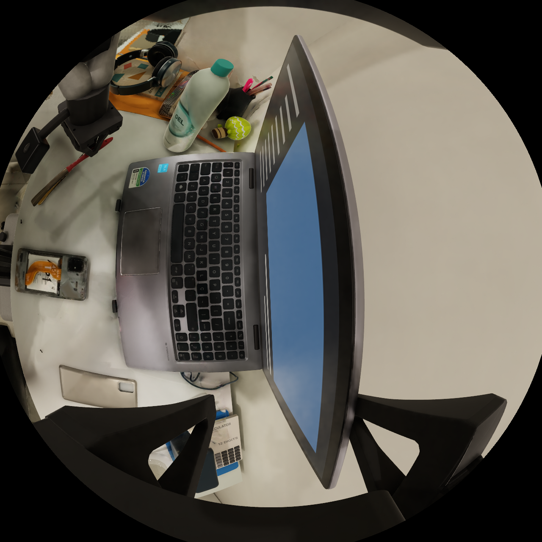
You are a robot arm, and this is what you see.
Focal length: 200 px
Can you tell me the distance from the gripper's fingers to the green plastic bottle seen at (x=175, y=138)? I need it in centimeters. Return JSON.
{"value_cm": 40.9}
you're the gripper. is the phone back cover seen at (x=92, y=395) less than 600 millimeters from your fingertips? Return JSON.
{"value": true}
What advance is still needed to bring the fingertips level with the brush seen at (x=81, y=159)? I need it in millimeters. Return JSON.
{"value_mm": 64}
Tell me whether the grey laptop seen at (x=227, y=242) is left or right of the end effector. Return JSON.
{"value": "left"}
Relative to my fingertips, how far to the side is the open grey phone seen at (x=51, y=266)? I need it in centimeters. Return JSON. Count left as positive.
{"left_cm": 34.9}
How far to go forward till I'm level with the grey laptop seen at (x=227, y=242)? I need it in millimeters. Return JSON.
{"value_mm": 187}
